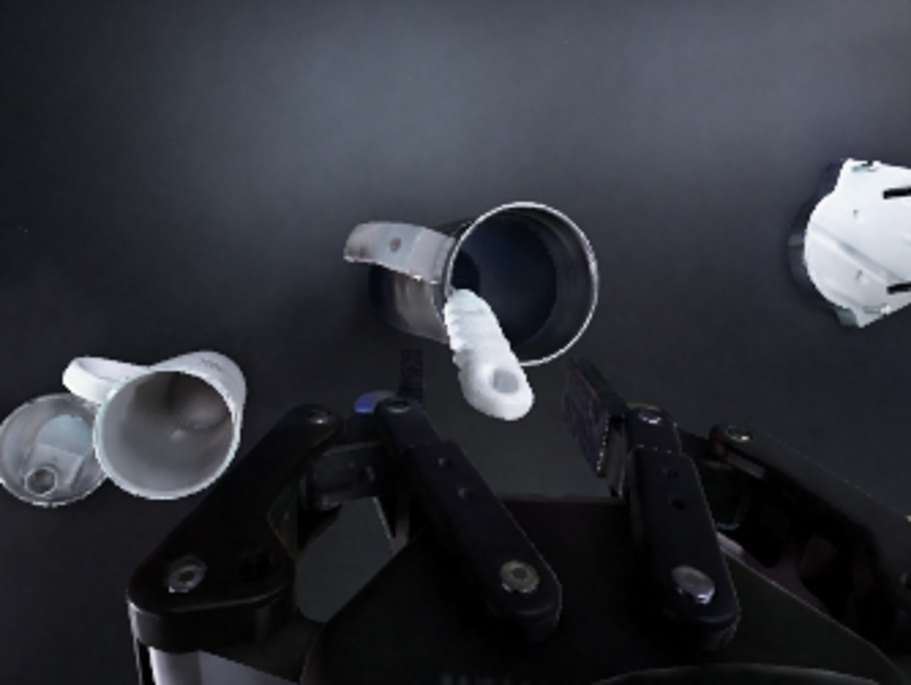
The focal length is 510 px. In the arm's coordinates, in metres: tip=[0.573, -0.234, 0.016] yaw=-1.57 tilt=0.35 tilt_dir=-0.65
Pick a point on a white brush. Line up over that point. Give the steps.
White brush: pixel (470, 326)
Where the gripper would land: (486, 373)
Offset right in the image ≈ -0.001 m
Offset up in the image ≈ 0.016 m
Image right, in the arm's axes = (cos(yaw), sin(yaw)) = (cos(-1.57), sin(-1.57)) = (0.001, -1.000)
Image up, in the arm's axes = (-sin(yaw), cos(yaw)) = (1.000, 0.001)
Move = offset right * image right + offset up * image up = -0.001 * (0.001, -1.000) + 0.016 * (1.000, 0.001) = (0.016, 0.001) m
New position = tip + move = (0.573, -0.234) + (0.016, 0.001) = (0.589, -0.233) m
Length of the move = sqrt(0.016^2 + 0.001^2) = 0.016 m
Lined up before the move (within 0.02 m)? 0.016 < 0.02, so yes
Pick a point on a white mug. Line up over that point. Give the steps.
White mug: pixel (175, 421)
Where the gripper would land: (486, 373)
Offset right in the image ≈ -0.160 m
Offset up in the image ≈ -0.094 m
Image right, in the arm's axes = (cos(yaw), sin(yaw)) = (cos(-1.57), sin(-1.57)) = (0.001, -1.000)
Image up, in the arm's axes = (-sin(yaw), cos(yaw)) = (1.000, 0.001)
Move = offset right * image right + offset up * image up = -0.160 * (0.001, -1.000) + (-0.094) * (1.000, 0.001) = (-0.094, 0.160) m
New position = tip + move = (0.573, -0.234) + (-0.094, 0.160) = (0.479, -0.074) m
Length of the move = sqrt((-0.094)^2 + 0.160^2) = 0.186 m
Lined up before the move (within 0.02 m)? 0.186 >= 0.02, so no
